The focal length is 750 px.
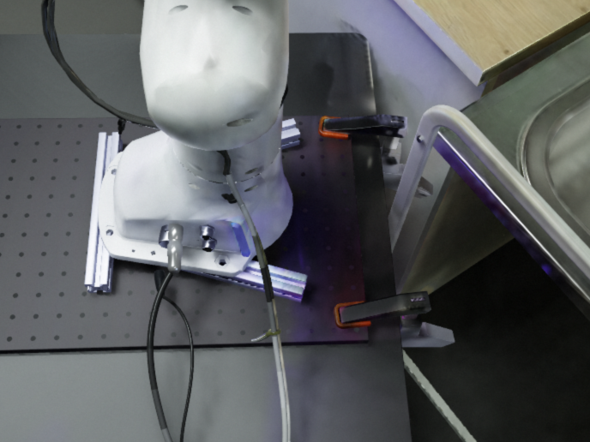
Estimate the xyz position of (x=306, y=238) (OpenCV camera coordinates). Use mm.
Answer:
(14, 21, 890)

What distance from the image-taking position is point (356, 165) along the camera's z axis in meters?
0.95

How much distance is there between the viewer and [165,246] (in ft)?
2.65

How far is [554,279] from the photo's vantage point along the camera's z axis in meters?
0.74

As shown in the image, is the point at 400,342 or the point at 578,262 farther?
the point at 400,342

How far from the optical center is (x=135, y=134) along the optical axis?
0.95 meters

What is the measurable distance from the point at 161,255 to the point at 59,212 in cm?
15.2

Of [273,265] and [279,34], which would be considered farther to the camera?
[273,265]

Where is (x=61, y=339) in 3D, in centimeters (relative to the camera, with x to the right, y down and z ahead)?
(-25.6, 13.0, 82.3)

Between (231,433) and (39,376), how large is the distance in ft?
0.72

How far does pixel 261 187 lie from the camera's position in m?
0.76

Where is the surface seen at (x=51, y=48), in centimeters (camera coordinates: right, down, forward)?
(-19.3, -13.7, 59.1)

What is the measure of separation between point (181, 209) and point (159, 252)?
0.09 meters

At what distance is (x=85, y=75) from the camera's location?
3.285 feet

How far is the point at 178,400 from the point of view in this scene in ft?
2.66

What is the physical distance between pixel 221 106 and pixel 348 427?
43.6 centimetres

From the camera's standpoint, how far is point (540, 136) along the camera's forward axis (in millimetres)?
790

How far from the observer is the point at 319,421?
806 mm

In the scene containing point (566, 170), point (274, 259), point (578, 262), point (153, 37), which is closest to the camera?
point (153, 37)

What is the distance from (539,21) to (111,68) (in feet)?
1.81

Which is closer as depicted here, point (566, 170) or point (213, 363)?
point (213, 363)

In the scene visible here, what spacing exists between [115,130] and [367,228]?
13.43 inches

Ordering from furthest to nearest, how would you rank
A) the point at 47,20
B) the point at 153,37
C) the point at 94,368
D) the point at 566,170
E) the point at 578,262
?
the point at 566,170 → the point at 94,368 → the point at 578,262 → the point at 47,20 → the point at 153,37
